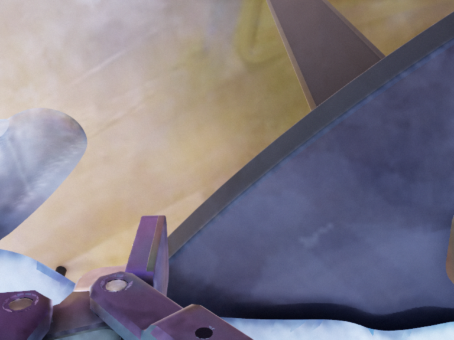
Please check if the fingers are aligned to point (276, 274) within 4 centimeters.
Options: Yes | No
Yes

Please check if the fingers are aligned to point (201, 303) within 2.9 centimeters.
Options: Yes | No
No

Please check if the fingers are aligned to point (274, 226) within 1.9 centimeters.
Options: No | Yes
Yes

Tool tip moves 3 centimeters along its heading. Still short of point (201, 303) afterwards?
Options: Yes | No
No

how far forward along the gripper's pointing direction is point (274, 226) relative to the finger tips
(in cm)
0.7 centimeters

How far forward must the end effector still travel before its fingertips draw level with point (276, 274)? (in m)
0.010 meters

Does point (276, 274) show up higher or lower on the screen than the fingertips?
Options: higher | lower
lower

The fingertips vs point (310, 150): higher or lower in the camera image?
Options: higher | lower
lower

